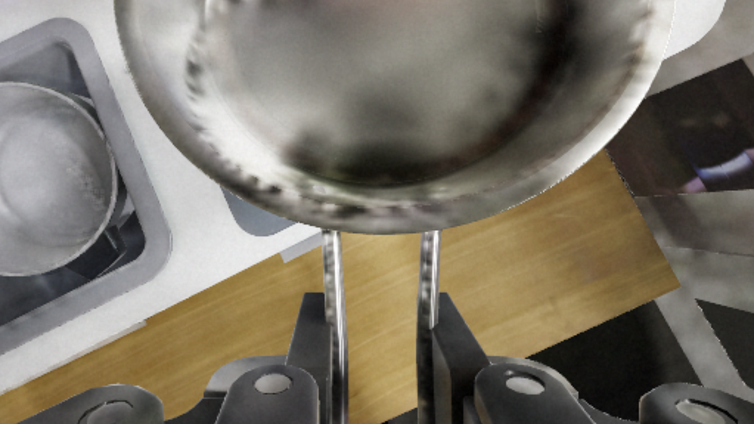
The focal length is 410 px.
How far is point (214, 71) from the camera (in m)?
0.113
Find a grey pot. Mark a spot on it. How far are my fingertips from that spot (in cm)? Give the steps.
Where the fingertips would meet: at (374, 335), depth: about 9.9 cm
Grey pot: at (27, 172), depth: about 31.8 cm
Ahead = object depth - fingertip depth = 31.8 - 9.9 = 21.9 cm
Right of the fingertips: about -25.1 cm
Down from the fingertips: about -2.8 cm
Total distance = sqrt(ahead^2 + right^2 + down^2) = sqrt(21.9^2 + (-25.1)^2 + (-2.8)^2) = 33.4 cm
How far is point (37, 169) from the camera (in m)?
0.318
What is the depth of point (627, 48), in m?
0.088
